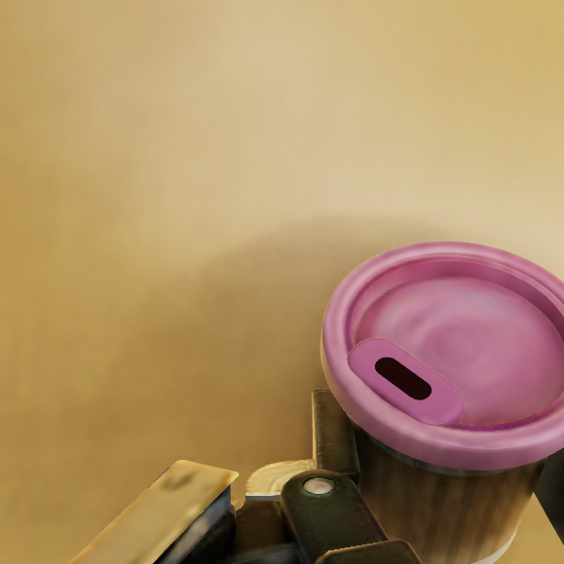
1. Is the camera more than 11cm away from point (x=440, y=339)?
Yes.
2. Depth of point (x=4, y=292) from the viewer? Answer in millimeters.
190mm from the camera.
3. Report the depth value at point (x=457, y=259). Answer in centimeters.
The camera is 15.7cm from point (x=457, y=259).
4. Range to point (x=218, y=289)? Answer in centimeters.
19.0cm from the camera.
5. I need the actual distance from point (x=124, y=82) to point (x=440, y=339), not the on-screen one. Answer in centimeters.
Around 9.4cm, point to point.
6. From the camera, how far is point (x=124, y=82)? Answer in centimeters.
It's roughly 18.4cm from the lens.
